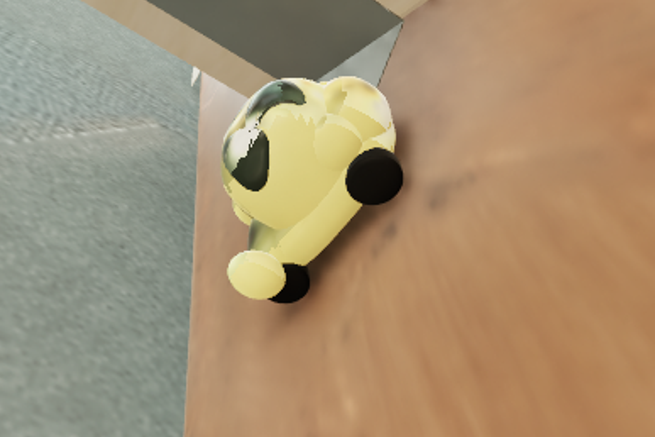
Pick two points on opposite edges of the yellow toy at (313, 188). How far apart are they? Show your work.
True size ≈ 2.7 cm
Edge pixels: (228, 195), (402, 181)
Apparent size = √((402 − 228)² + (195 − 181)²) = 175 px
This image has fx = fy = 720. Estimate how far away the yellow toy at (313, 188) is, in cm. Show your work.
Depth = focal length × true size / apparent size = 720 × 2.7 / 175 = 11.1 cm
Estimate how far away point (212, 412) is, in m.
0.143
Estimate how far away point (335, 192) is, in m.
0.112
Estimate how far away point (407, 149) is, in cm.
11.6
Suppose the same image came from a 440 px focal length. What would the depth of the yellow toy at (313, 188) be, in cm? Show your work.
Depth = focal length × true size / apparent size = 440 × 2.7 / 175 = 6.8 cm
